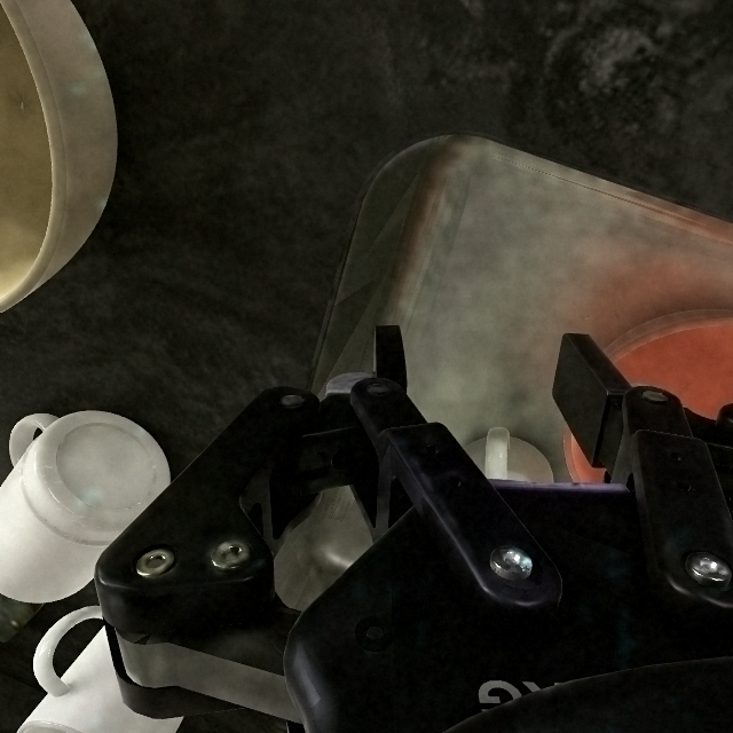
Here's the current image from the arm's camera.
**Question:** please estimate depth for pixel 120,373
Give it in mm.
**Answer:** 302 mm

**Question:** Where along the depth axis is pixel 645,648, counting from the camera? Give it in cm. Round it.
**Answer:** 7 cm

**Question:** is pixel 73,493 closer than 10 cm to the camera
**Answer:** no

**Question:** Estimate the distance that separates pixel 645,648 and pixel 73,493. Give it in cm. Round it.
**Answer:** 26 cm

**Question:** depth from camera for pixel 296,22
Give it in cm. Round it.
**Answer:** 21 cm

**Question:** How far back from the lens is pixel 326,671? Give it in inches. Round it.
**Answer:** 3 in

